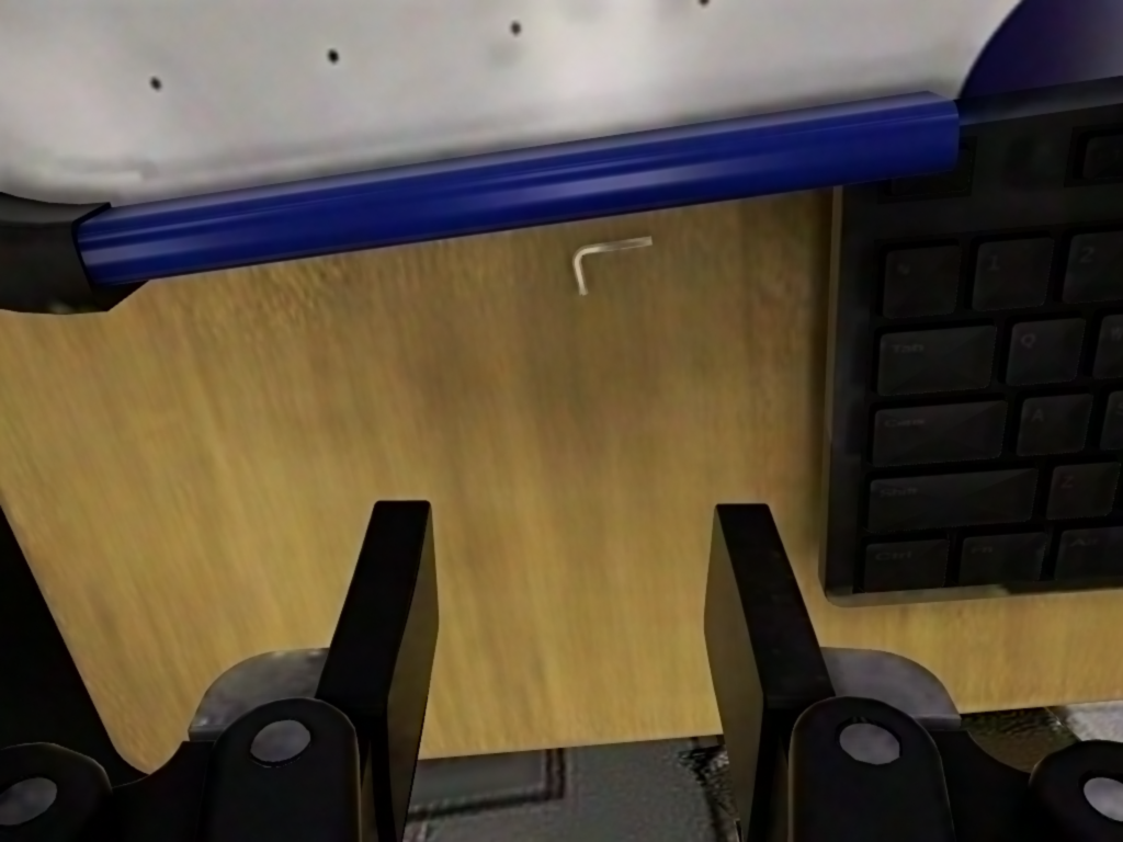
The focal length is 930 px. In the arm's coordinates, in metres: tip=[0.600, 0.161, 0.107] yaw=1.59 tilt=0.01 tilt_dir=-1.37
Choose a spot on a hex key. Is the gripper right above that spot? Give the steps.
Hex key: pixel (622, 242)
Where the gripper would land: (573, 282)
Error right in the picture ≈ 0.011 m
Error up in the picture ≈ 0.011 m
Picture right, in the arm's axes = (cos(yaw), sin(yaw)) = (cos(1.59), sin(1.59)) = (-0.019, 1.000)
Picture up, in the arm's axes = (-sin(yaw), cos(yaw)) = (-1.000, -0.019)
Move = error right * picture right + error up * picture up = 0.011 * (-0.019, 1.000) + 0.011 * (-1.000, -0.019) = (-0.011, 0.011) m
Goal = tip + move = (0.600, 0.161) + (-0.011, 0.011) = (0.589, 0.172) m
Length of the move = sqrt((-0.011)^2 + 0.011^2) = 0.016 m
Lined up (within 0.02 m)? 0.016 < 0.02, so yes
